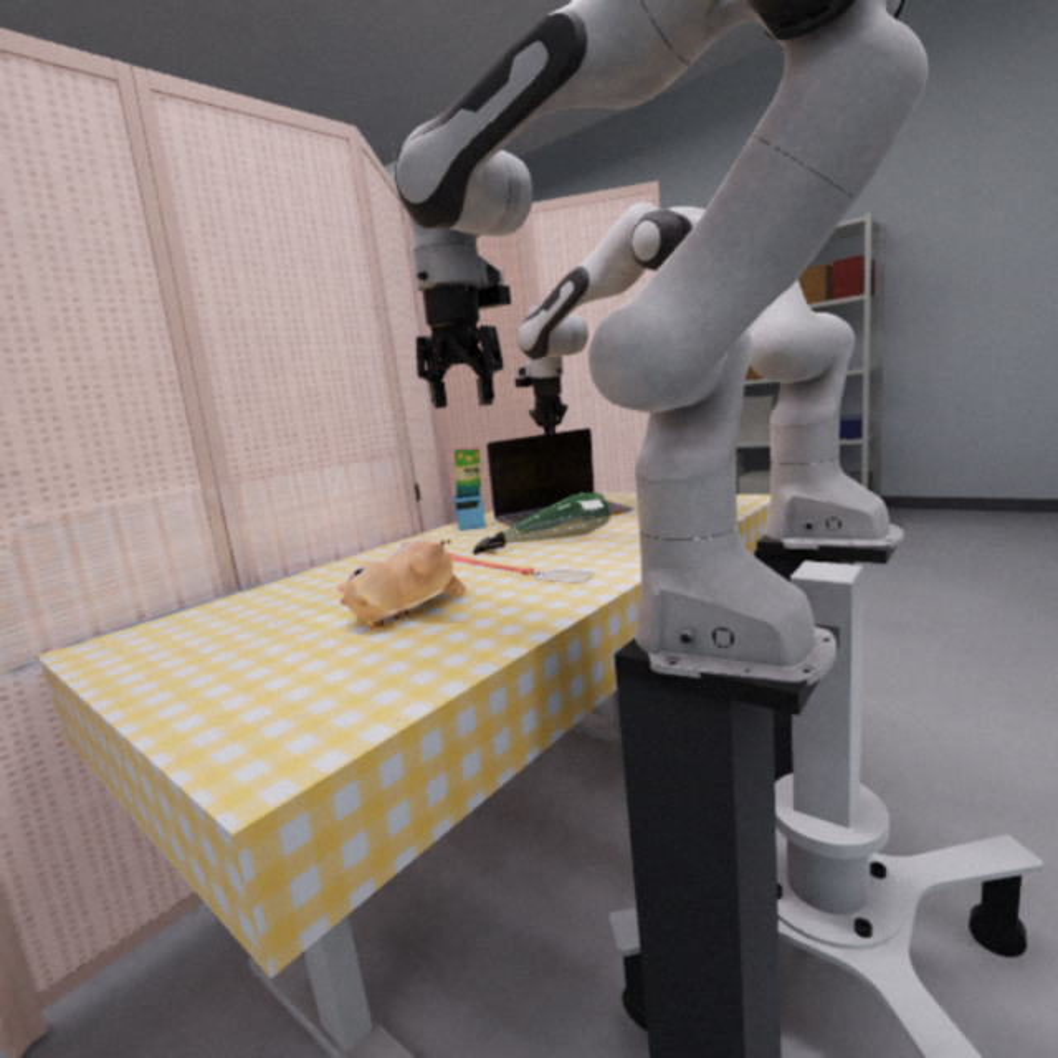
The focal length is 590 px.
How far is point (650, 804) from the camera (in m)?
0.73
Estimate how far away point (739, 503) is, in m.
1.47
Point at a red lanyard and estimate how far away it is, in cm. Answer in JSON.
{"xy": [557, 576], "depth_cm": 106.3}
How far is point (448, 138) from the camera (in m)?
0.62
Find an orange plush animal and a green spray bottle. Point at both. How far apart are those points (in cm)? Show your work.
Orange plush animal: at (405, 581), depth ≈ 93.1 cm
Green spray bottle: at (539, 528), depth ≈ 129.0 cm
Difference in the image plane ≈ 23.3 cm
Depth difference = 129.0 - 93.1 = 35.9 cm
Total distance = √(difference in the image plane² + depth difference²) = √(23.3² + 35.9²) = 42.8 cm
